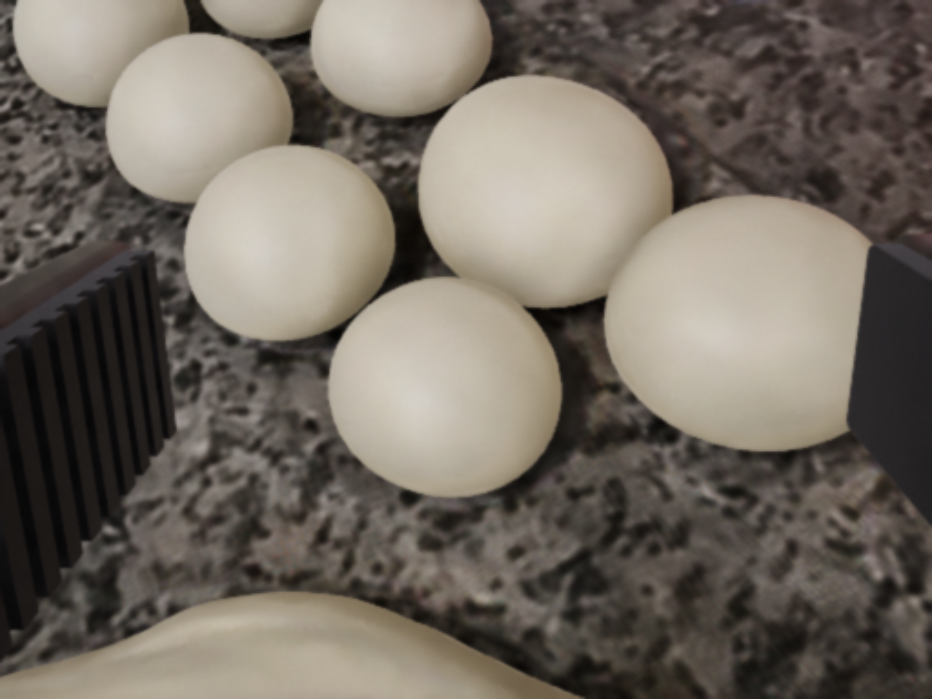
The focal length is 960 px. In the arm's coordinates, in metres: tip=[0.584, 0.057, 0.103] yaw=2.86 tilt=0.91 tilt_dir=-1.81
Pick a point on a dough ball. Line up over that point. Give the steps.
Dough ball: at (758, 335)
Spot straight below the gripper: (533, 608)
Offset right in the picture: about 0.049 m
Offset up in the picture: about 0.044 m
Picture right, in the arm's axes = (cos(yaw), sin(yaw)) = (cos(2.86), sin(2.86)) = (-0.961, 0.278)
Picture up, in the arm's axes = (-sin(yaw), cos(yaw)) = (-0.278, -0.961)
Move = offset right * picture right + offset up * picture up = 0.049 * (-0.961, 0.278) + 0.044 * (-0.278, -0.961) = (-0.059, -0.029) m
Goal = tip + move = (0.584, 0.057) + (-0.059, -0.029) = (0.525, 0.028) m
Distance to move = sqrt((-0.059)^2 + (-0.029)^2) = 0.066 m
Already lined up (within 0.02 m)? 0.066 >= 0.02, so no
